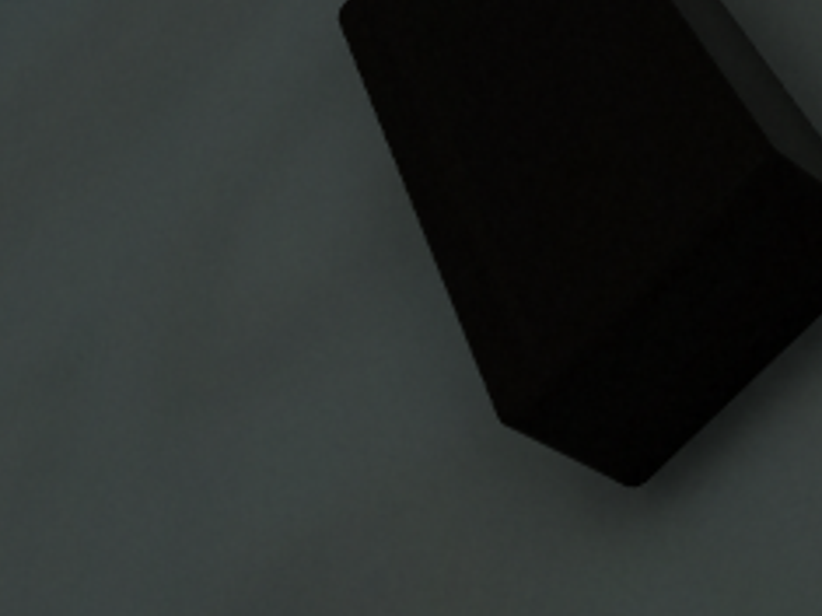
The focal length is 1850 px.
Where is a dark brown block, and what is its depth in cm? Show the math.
Position in the image: (557, 243)
Edges: (432, 255), (741, 28)
Size in the image = √((741 − 432)² + (255 − 28)²) = 383 px
Actual size ≈ 3.0 cm
Depth = focal length × actual size ÷ size in the image = 1850 × 3.0 ÷ 383 = 14.5 cm
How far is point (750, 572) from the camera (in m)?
0.127
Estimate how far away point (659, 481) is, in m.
0.138
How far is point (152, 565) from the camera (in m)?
0.181
